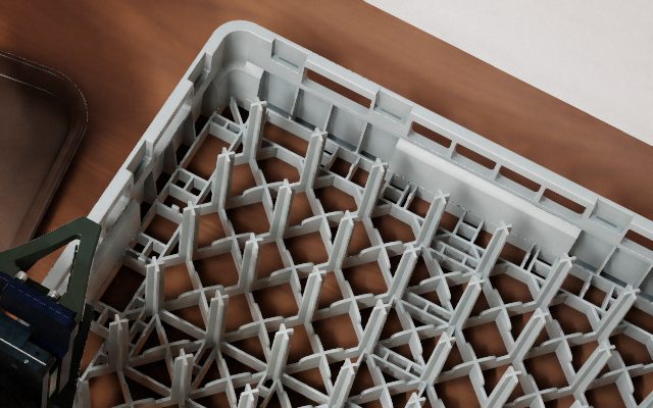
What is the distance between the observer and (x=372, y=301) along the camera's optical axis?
3.756 ft

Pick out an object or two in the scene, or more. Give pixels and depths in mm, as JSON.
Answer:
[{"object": "grey dishwasher rack", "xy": [455, 182], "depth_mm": 1166}]

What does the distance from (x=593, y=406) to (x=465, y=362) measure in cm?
11.3

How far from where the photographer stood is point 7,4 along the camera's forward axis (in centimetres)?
124.9

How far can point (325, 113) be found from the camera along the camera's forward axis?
1201 millimetres

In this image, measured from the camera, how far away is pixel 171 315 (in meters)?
1.114

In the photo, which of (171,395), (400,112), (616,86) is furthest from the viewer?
(616,86)

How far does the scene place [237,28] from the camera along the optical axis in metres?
1.145

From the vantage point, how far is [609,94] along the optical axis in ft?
4.056

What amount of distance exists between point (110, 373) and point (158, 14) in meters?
0.334

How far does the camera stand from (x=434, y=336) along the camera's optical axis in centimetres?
114.7

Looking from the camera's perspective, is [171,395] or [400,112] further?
[400,112]

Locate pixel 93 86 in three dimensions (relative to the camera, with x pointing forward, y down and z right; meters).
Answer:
(1.222, -0.099, -0.196)

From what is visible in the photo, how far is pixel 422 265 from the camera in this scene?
1.182 m

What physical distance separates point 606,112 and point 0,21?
0.527 metres

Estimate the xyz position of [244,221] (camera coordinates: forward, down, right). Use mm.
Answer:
(1180, 15, -67)

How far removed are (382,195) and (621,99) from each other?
226 millimetres

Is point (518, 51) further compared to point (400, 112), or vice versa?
point (518, 51)
